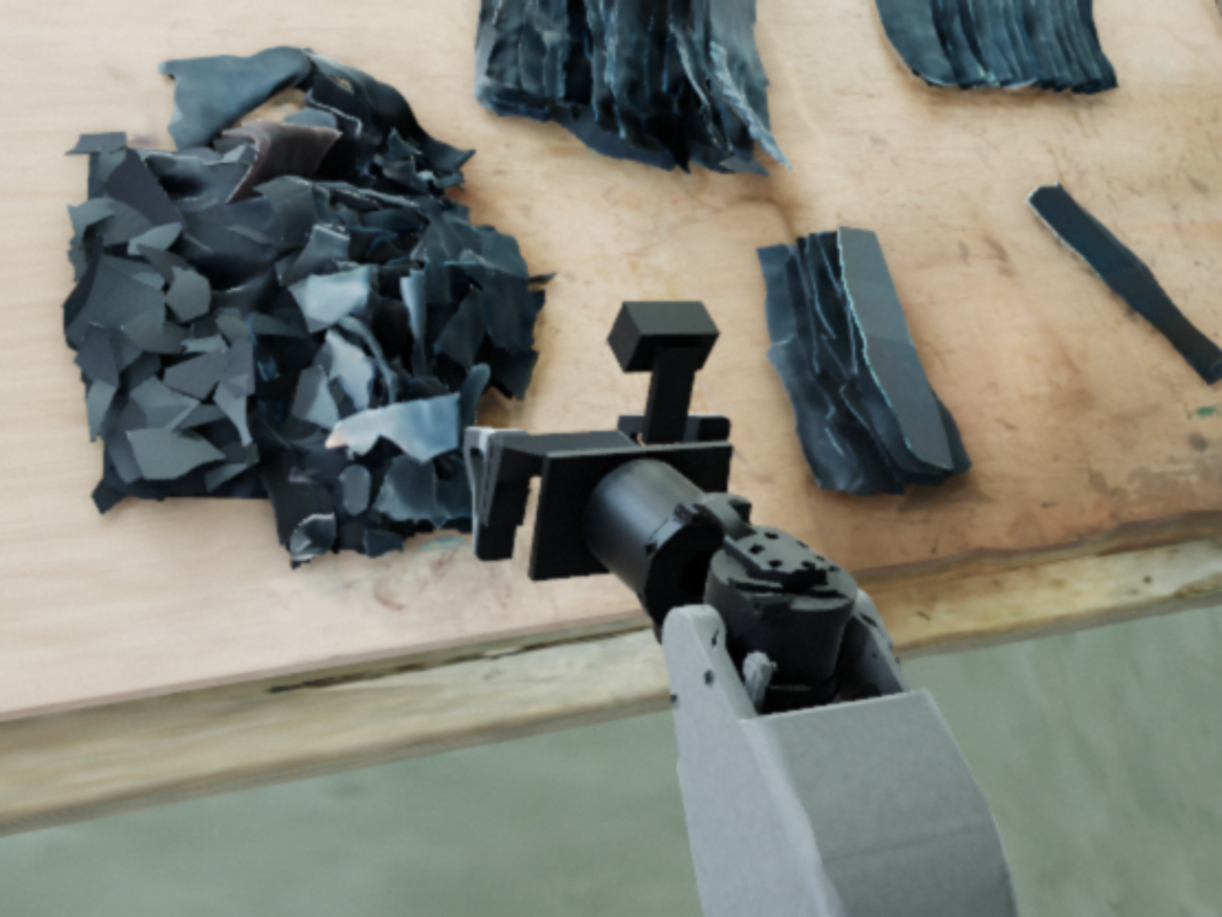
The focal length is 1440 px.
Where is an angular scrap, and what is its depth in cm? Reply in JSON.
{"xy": [341, 289], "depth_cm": 89.9}
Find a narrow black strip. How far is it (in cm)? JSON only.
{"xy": [1084, 242], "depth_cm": 116.0}
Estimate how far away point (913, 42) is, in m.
1.190
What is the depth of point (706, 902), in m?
0.583
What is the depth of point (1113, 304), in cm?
114.8
